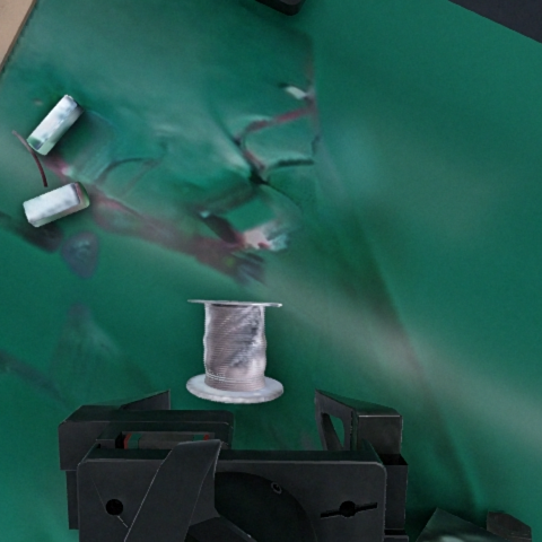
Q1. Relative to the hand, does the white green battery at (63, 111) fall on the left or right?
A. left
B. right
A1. A. left

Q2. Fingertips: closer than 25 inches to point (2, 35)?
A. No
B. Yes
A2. B. Yes

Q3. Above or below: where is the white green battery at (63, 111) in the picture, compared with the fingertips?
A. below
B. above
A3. B. above

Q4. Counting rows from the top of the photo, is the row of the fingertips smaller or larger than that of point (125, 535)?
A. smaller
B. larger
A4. A. smaller

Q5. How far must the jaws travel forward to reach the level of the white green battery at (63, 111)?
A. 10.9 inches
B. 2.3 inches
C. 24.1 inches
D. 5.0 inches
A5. B. 2.3 inches

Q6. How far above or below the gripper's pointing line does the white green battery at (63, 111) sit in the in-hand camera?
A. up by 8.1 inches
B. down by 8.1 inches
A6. A. up by 8.1 inches

